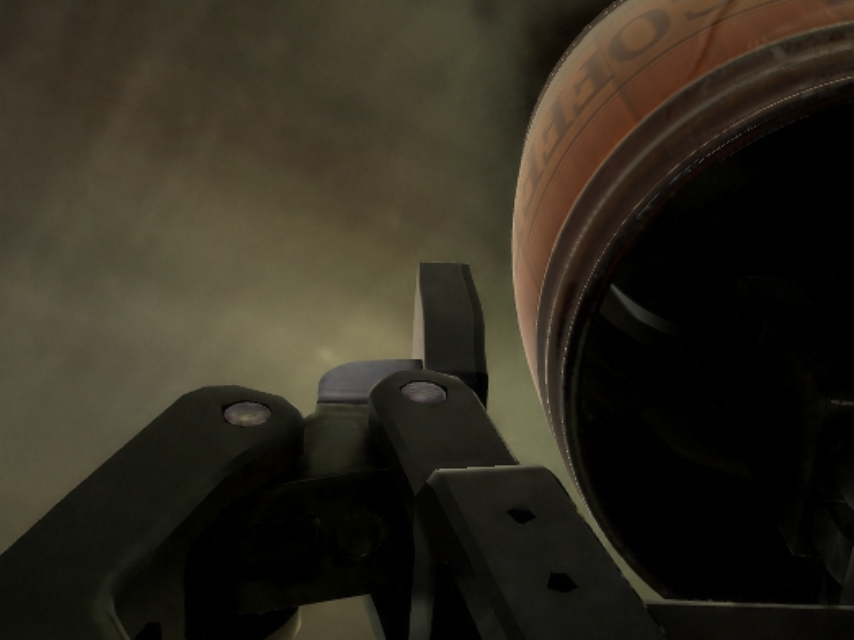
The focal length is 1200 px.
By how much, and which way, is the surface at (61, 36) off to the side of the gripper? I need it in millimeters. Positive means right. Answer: -98
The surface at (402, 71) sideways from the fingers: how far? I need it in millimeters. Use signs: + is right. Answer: -27
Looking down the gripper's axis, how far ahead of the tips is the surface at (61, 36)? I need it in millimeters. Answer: 96
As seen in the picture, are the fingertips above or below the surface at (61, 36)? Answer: below
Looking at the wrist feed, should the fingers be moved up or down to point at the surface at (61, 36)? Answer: up
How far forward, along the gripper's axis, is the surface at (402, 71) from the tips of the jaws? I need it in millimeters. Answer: 90
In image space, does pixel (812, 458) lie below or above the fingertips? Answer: below
